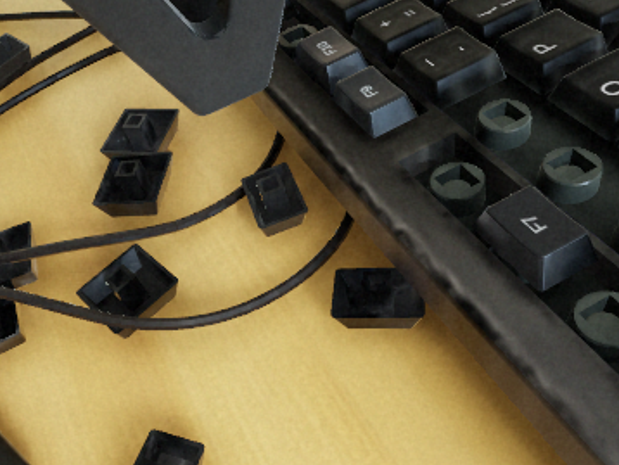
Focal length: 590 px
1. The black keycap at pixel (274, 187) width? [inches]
0.5 inches
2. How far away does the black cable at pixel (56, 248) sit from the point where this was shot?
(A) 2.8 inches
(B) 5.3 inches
(B)
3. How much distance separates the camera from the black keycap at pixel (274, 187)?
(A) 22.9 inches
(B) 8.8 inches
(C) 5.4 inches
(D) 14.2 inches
(C)
